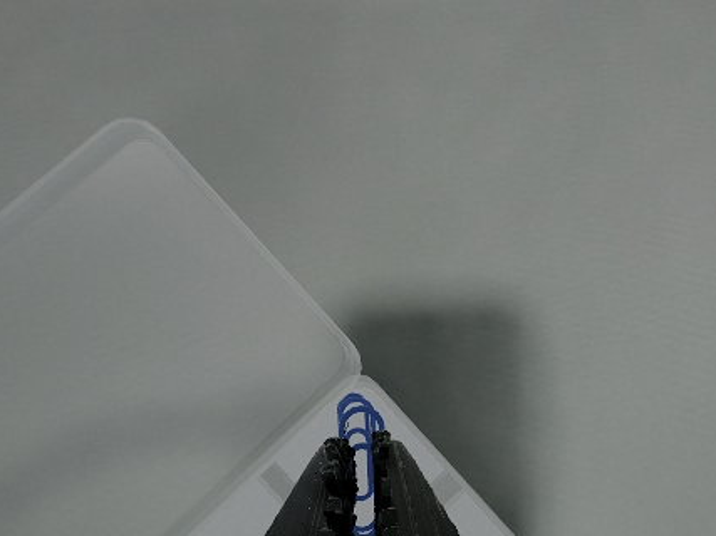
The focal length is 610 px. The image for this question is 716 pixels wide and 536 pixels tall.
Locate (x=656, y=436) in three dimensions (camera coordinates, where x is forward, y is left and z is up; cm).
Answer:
(13.1, -6.5, -3.6)

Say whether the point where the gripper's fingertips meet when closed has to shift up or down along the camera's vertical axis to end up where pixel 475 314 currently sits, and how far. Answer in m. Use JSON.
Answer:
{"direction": "up", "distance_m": 0.022}

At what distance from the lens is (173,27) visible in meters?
0.136

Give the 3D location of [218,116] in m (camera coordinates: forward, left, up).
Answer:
(0.134, 0.031, 0.033)

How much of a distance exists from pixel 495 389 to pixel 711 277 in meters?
0.055

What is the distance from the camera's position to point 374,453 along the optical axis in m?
0.087

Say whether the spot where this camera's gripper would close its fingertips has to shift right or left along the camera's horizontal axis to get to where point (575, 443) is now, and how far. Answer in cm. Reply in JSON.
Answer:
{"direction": "right", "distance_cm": 4.6}

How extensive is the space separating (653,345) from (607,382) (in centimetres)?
1.3

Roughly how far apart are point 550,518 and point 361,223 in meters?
0.075

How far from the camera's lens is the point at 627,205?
136 millimetres

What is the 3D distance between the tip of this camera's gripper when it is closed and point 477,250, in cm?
5.6

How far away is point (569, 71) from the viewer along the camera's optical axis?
0.138m

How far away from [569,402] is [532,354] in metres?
0.013

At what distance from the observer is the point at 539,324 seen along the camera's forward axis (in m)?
0.133

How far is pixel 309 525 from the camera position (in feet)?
0.225

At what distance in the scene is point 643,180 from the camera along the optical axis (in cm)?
13.7

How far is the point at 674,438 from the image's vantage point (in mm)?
131

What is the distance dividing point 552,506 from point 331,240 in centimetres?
7.4

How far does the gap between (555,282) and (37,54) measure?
124 mm

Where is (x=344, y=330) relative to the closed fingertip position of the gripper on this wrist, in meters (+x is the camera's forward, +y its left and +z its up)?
(0.032, 0.004, 0.019)

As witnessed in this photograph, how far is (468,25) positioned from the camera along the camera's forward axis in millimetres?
139

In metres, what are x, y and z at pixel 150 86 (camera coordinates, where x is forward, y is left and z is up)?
(0.134, 0.046, 0.040)
